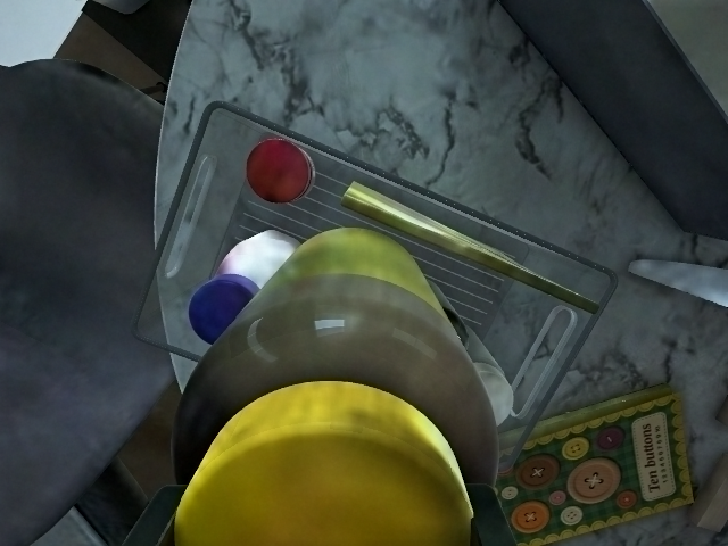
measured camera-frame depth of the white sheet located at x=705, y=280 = 32.0 cm
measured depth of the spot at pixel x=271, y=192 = 30.6 cm
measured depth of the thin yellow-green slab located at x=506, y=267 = 21.3 cm
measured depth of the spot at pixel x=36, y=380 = 62.0 cm
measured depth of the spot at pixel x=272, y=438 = 7.0 cm
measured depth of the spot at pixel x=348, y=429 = 7.0 cm
